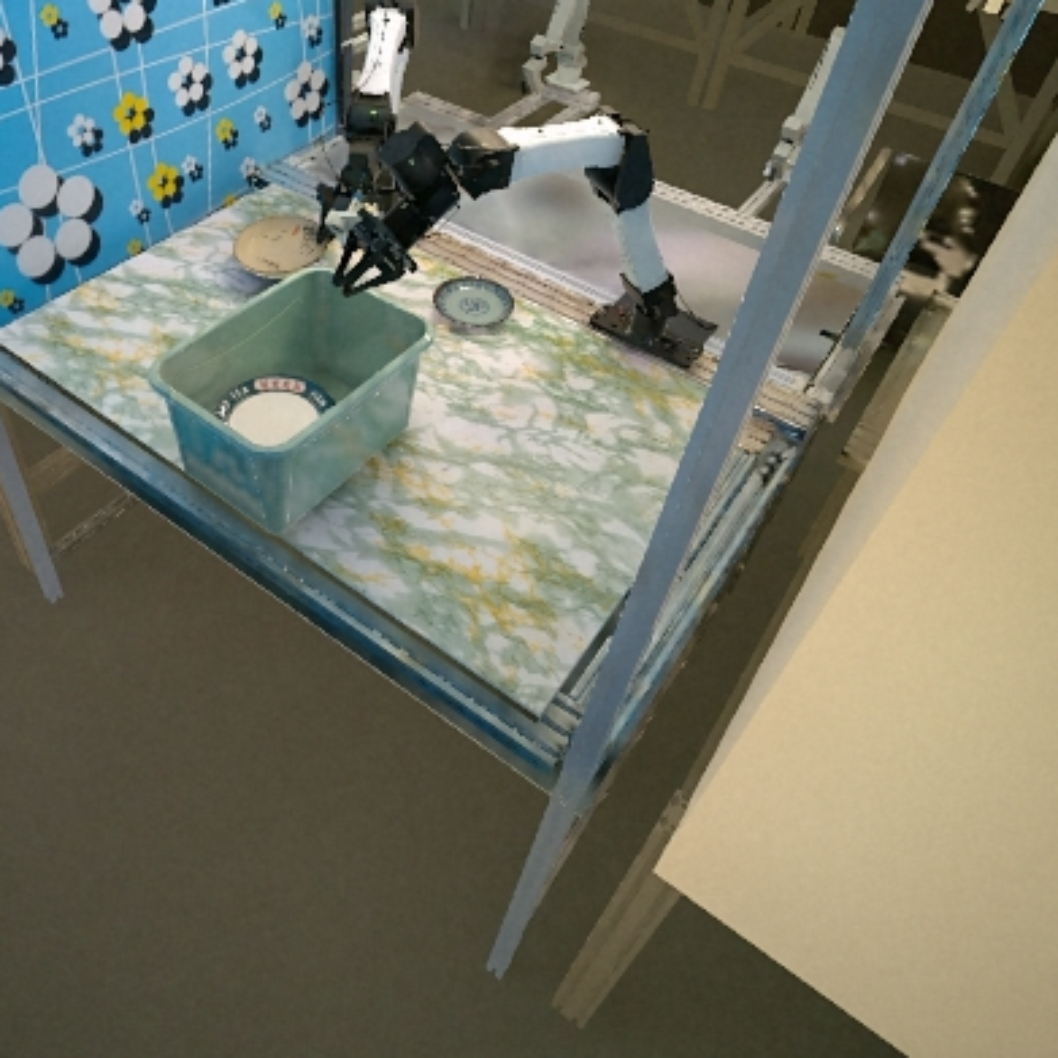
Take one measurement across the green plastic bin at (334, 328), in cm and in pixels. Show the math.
Actual span ≈ 38.9 cm
Edge pixels: (187, 473), (391, 300)
Span in pixels = √((391 - 187)² + (473 - 300)²) = 267 px
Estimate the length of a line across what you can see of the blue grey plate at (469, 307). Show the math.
Actual span ≈ 14.9 cm
Edge pixels: (433, 301), (514, 301)
Span in pixels = 514 - 433 = 81 px
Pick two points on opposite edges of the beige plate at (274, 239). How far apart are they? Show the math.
Actual span ≈ 17.4 cm
Edge pixels: (233, 247), (326, 247)
Span in pixels = 326 - 233 = 93 px
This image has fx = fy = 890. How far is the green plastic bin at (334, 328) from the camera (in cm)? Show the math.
Depth = focal length · actual span / span in pixels = 890 · 38.9 / 267 = 129.7 cm
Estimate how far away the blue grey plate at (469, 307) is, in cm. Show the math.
Depth = focal length · actual span / span in pixels = 890 · 14.9 / 81 = 163.7 cm
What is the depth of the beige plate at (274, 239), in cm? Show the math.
Depth = focal length · actual span / span in pixels = 890 · 17.4 / 93 = 166.5 cm
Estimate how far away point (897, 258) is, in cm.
150.6
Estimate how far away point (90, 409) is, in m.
1.417
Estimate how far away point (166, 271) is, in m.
1.683
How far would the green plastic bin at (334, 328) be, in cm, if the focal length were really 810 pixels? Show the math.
Depth = focal length · actual span / span in pixels = 810 · 38.9 / 267 = 118.0 cm
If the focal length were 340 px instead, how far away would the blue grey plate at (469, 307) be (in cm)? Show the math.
Depth = focal length · actual span / span in pixels = 340 · 14.9 / 81 = 62.5 cm
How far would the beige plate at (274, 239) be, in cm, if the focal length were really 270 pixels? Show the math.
Depth = focal length · actual span / span in pixels = 270 · 17.4 / 93 = 50.5 cm
